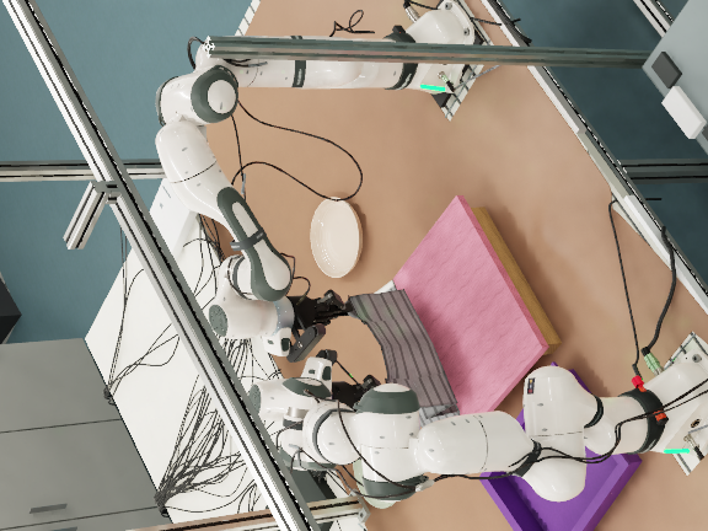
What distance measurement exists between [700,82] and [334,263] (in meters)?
1.17

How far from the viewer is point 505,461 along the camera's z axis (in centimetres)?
348.2

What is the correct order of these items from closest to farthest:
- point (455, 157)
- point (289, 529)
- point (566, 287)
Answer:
point (289, 529) < point (566, 287) < point (455, 157)

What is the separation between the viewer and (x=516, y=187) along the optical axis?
4165 millimetres

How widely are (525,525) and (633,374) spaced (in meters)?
0.46

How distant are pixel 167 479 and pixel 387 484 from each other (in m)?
2.02

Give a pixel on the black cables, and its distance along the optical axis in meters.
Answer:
[181, 488], 5.326 meters

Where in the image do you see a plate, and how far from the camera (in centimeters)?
(337, 246), 469.0 centimeters

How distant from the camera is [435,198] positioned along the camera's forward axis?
438.8 cm

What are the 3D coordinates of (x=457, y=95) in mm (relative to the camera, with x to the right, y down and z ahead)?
(237, -389, 4303)

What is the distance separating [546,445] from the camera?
3.53 metres

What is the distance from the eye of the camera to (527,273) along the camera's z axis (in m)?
4.15

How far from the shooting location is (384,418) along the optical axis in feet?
11.32

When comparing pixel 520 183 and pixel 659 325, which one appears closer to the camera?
pixel 659 325

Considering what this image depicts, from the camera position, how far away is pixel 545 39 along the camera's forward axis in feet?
16.86

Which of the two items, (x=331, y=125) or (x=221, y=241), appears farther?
(x=221, y=241)

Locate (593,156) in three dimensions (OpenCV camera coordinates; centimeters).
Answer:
(50.5, -23.0, 397.9)

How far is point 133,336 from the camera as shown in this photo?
5.52 metres

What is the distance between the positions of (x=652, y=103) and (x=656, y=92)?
1.29 inches
